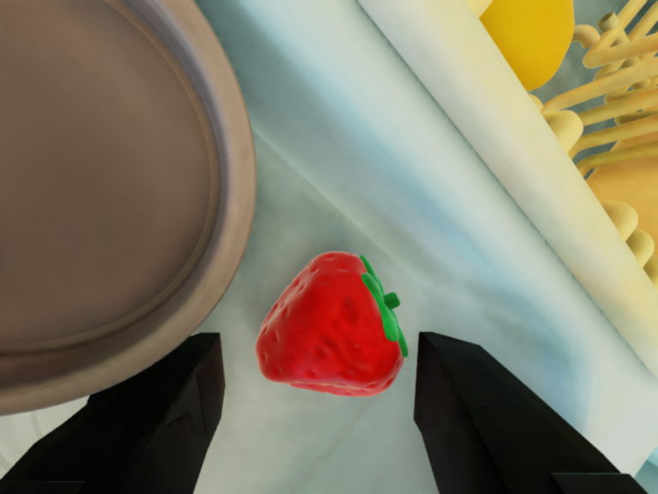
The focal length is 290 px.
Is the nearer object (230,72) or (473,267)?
(230,72)

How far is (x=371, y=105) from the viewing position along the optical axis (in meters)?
0.04

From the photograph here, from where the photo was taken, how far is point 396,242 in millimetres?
87

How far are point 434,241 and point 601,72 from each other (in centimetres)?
8.9

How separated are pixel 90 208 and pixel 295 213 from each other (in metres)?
0.06

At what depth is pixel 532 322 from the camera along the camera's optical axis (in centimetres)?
6.7

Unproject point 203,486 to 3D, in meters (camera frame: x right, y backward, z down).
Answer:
(-0.046, -0.107, 0.088)

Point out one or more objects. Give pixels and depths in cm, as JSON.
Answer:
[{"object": "red toy", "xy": [338, 302], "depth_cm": 6.8}]

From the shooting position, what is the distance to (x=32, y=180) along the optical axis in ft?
0.14

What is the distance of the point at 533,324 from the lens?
0.224 feet

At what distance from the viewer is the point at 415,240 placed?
2.91 inches

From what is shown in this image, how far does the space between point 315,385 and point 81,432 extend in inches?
2.05

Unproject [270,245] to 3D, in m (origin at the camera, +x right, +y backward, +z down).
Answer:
(-0.020, -0.099, 0.000)

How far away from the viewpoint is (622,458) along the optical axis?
7.3 centimetres

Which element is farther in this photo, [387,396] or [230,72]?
[387,396]

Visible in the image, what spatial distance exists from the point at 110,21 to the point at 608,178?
0.434ft

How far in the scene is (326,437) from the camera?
117 mm

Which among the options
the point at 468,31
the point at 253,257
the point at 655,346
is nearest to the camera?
the point at 468,31
